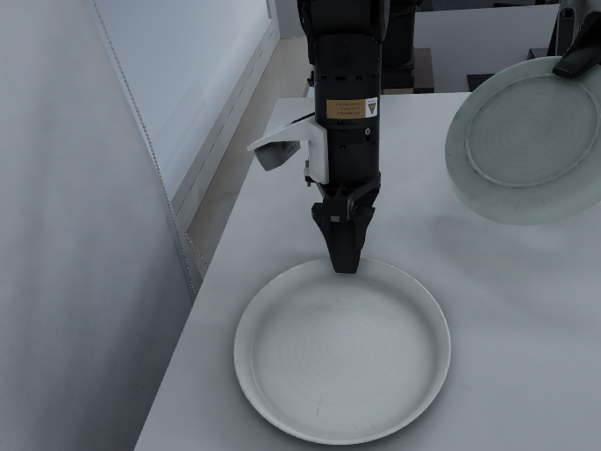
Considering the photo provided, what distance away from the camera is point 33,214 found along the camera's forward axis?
1.464ft

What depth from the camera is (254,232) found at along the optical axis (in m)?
0.536

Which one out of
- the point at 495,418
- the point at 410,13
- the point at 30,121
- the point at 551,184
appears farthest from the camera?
the point at 410,13

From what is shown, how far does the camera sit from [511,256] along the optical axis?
0.458m

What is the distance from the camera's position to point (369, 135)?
0.384 metres

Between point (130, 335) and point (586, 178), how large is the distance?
1.836 feet

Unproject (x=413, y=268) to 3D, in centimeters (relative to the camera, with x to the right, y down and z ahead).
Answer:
(11.7, 4.5, 46.3)

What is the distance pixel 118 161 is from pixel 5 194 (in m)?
0.178

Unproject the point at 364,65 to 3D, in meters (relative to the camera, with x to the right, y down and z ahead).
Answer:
(0.051, -0.127, 0.358)

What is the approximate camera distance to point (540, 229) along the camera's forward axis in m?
0.481

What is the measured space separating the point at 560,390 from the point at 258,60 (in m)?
1.585

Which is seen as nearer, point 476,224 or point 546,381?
point 546,381

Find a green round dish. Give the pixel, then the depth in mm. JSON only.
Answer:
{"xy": [524, 152], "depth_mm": 434}

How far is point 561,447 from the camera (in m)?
0.322

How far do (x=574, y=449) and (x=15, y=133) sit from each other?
0.530 meters

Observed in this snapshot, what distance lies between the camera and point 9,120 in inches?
16.40

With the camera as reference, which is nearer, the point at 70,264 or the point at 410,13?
the point at 70,264

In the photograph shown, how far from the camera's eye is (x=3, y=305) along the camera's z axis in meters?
0.414

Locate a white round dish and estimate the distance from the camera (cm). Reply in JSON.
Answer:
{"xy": [320, 343], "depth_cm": 40.7}
